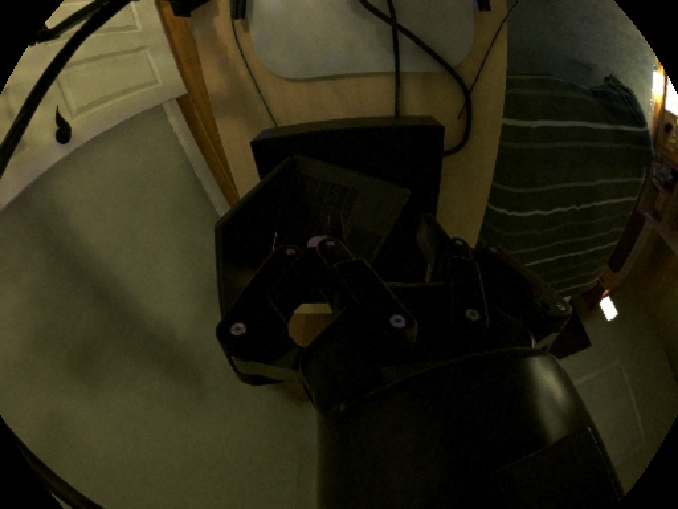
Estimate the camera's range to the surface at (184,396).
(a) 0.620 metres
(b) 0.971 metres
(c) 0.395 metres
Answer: b
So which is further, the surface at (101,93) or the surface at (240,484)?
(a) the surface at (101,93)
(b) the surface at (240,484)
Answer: b
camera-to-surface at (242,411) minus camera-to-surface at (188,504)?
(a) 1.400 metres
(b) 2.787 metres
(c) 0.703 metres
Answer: c
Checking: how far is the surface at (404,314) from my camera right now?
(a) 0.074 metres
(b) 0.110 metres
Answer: a
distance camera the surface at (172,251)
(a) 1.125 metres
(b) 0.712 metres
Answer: a
